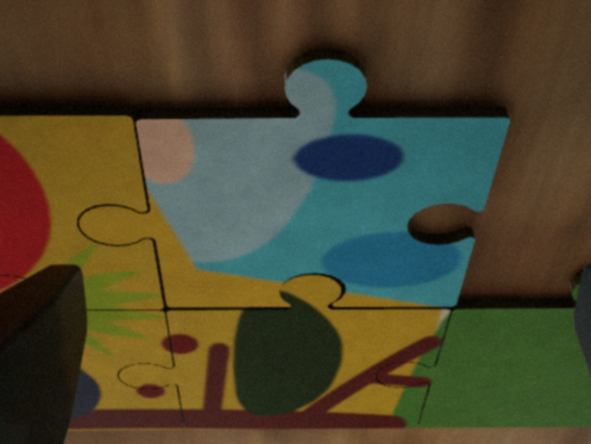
The image puts pixel (184, 167) at a depth of 13.2 cm.
Measured in 3D, the distance from pixel (194, 89) to pixel (184, 167) is 1.4 cm.
The camera depth at pixel (536, 89) is 12.7 cm.
Straight-line distance, pixel (402, 191) to pixel (536, 89): 2.7 cm.
Pixel (555, 148) has a depth from the camera of 13.7 cm.
In the comparison between pixel (402, 191) and pixel (157, 401), the closer to the camera is pixel (402, 191).
Pixel (555, 148) and pixel (473, 100) are 1.9 cm apart.
